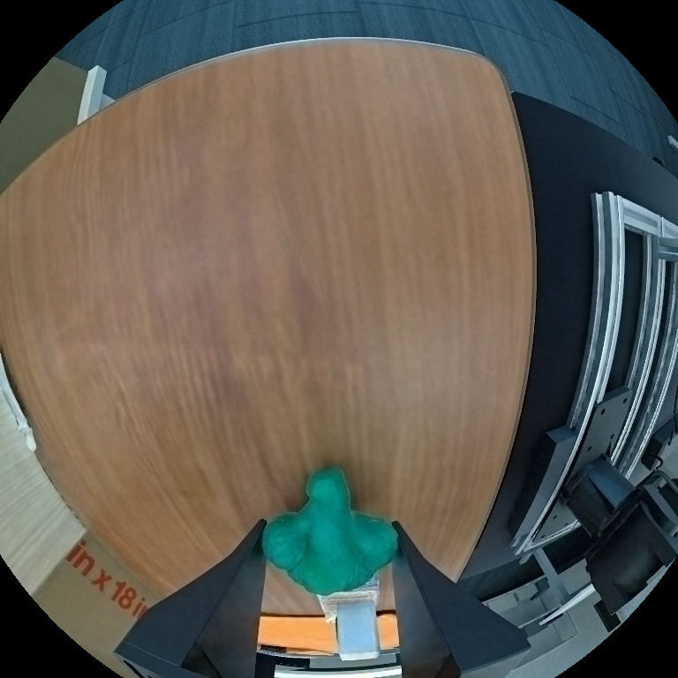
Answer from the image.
From the viewpoint of this photo, the green broccoli at 337,559 is 76 millimetres away.
Of point 637,294 and point 384,406, the one sitting further away is point 637,294.
Seen from the camera, the white block at 363,626 lies at a depth of 90 millimetres.
From the viewpoint of this photo, point 399,422 is 103 millimetres away.
